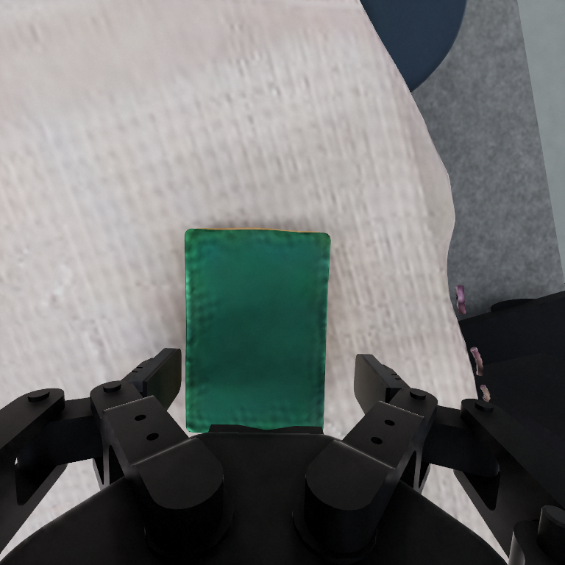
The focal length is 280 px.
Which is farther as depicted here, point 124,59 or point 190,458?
point 124,59

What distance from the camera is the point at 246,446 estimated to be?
6.9cm

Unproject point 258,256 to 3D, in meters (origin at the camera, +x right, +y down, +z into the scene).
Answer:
(-0.011, -0.012, 0.128)

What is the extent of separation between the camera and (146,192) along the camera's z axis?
151 millimetres

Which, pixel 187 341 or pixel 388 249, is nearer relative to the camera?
pixel 187 341

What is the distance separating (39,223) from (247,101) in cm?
12.8

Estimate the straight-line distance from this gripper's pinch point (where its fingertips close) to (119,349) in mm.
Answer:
86

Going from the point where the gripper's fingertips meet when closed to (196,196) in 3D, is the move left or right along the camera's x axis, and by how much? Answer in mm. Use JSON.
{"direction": "left", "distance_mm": 40}

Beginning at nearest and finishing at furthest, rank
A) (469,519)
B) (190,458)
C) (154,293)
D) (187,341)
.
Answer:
(190,458) → (187,341) → (154,293) → (469,519)

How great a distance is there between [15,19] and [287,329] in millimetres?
203

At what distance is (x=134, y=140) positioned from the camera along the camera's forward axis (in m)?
0.148

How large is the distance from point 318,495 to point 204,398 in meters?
0.100

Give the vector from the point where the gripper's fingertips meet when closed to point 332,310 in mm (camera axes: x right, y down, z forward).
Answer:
(35, -26, 16)

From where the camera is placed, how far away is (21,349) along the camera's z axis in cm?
15.8

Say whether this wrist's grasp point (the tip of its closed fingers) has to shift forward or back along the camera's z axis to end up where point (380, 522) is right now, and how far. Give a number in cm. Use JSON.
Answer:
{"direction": "back", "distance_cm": 9.4}

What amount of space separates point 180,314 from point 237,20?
6.12 inches

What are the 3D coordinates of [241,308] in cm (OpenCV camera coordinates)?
(-1.9, 1.2, 13.0)

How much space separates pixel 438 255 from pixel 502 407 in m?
0.331

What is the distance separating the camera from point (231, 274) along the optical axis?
0.420ft

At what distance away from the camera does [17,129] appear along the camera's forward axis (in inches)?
5.72

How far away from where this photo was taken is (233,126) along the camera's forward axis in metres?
0.149

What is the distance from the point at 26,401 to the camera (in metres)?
0.082

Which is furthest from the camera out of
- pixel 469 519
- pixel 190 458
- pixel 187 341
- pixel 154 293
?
pixel 469 519

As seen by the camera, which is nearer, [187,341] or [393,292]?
[187,341]

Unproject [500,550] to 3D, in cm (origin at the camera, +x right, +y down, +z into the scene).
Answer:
(14.1, 17.3, 18.3)

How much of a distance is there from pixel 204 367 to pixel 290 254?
6.6 cm

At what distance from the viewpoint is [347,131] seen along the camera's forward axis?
0.495ft
